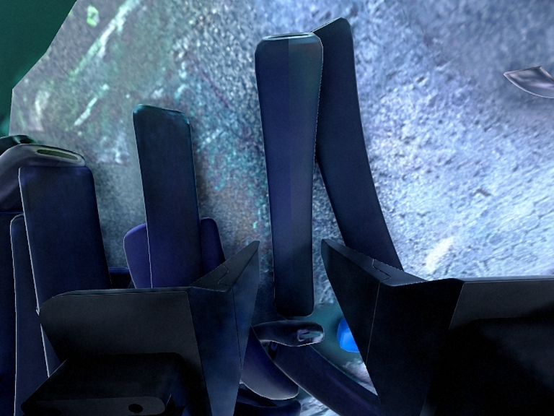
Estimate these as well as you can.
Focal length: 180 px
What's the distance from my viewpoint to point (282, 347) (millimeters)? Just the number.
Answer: 112
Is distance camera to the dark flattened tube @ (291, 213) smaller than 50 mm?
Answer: No.
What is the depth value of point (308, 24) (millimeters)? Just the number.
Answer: 86
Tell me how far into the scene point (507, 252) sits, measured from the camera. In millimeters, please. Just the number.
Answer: 116
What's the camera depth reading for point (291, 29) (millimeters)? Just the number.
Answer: 86
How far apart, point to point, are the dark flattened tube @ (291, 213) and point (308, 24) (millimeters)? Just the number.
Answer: 93
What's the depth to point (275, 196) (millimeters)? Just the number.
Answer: 99
